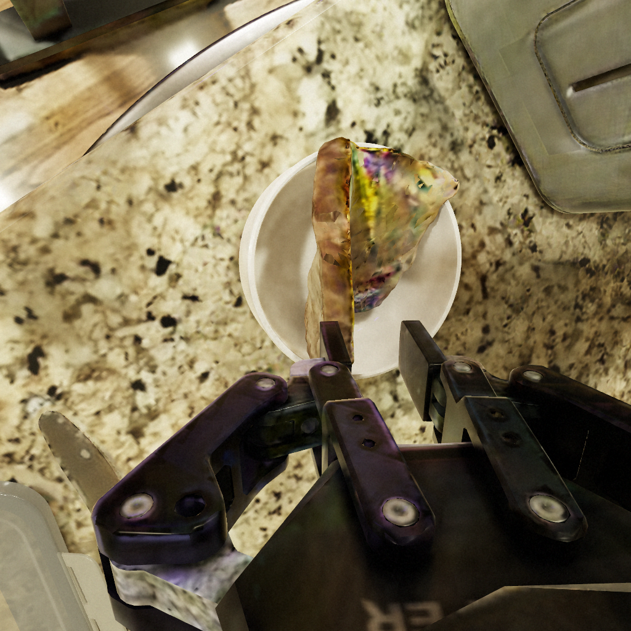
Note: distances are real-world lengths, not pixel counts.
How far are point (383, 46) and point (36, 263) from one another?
214mm

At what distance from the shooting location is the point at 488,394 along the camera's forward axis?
0.117 meters

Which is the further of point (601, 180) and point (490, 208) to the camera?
point (490, 208)

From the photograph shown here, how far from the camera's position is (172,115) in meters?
0.219

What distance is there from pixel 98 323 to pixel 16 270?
4.3cm

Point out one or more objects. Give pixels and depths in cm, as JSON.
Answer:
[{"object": "bread slice", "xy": [367, 264], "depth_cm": 22.0}, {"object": "dinner knife", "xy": [66, 448], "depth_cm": 22.9}]

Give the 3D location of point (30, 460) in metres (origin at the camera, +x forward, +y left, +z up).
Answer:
(0.225, 0.144, -0.073)

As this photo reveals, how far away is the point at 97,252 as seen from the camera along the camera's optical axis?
8.61 inches

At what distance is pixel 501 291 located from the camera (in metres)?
0.306

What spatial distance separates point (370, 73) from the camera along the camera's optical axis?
248 millimetres

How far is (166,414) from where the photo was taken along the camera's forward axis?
0.802ft

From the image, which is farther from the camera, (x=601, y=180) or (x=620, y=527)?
(x=601, y=180)

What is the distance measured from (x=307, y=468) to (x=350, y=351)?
0.432ft

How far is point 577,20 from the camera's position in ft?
0.638

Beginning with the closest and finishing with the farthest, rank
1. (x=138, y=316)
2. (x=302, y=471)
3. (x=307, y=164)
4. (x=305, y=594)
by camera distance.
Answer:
(x=305, y=594)
(x=307, y=164)
(x=138, y=316)
(x=302, y=471)

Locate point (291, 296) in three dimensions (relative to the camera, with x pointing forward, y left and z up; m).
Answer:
(0.248, 0.013, 0.011)

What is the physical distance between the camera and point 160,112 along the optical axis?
21.8 centimetres

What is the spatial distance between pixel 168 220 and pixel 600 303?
1.034ft
